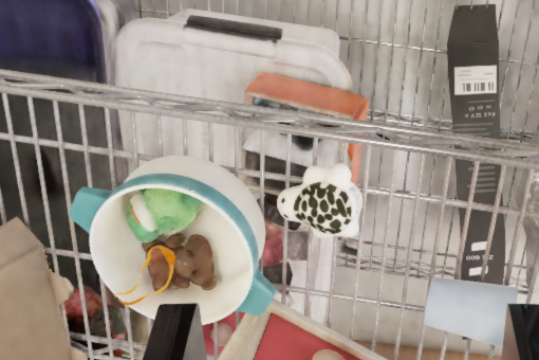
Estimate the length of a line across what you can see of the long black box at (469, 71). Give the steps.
Physical size ≈ 6.3 cm
Edge pixels: (448, 72), (498, 71)
Size in the image = √((498 - 448)² + (72 - 71)²) = 50 px
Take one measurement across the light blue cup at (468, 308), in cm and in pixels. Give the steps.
Physical size ≈ 4.3 cm
Edge pixels: (461, 335), (476, 281)
Size in the image = √((476 - 461)² + (335 - 281)²) = 56 px
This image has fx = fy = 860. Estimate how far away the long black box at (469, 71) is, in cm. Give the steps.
Depth = focal length · physical size / size in the image = 860 · 6.3 / 50 = 108.4 cm
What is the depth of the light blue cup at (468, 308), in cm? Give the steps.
Depth = focal length · physical size / size in the image = 860 · 4.3 / 56 = 66.0 cm
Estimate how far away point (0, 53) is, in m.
1.047
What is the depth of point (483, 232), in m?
1.197
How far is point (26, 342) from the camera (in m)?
0.745
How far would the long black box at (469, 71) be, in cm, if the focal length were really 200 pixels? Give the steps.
Depth = focal length · physical size / size in the image = 200 · 6.3 / 50 = 25.2 cm
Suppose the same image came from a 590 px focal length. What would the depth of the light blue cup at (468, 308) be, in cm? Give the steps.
Depth = focal length · physical size / size in the image = 590 · 4.3 / 56 = 45.3 cm
